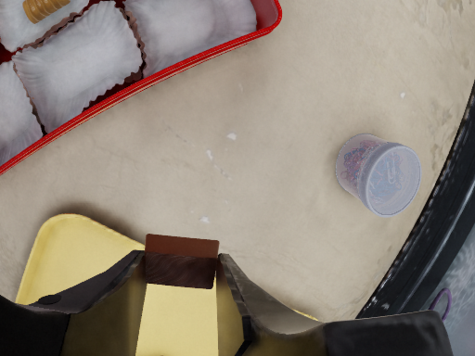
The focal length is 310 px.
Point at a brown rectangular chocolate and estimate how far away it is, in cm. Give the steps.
Pixel: (198, 269)
Edges: (144, 258), (216, 265)
Apparent size = √((216 - 144)² + (265 - 258)²) = 72 px
Real size ≈ 3.2 cm
Distance from the camera = focal length · real size / apparent size = 310 · 3.2 / 72 = 13.8 cm
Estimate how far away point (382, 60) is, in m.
0.22
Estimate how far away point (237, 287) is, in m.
0.10
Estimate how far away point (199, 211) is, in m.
0.25
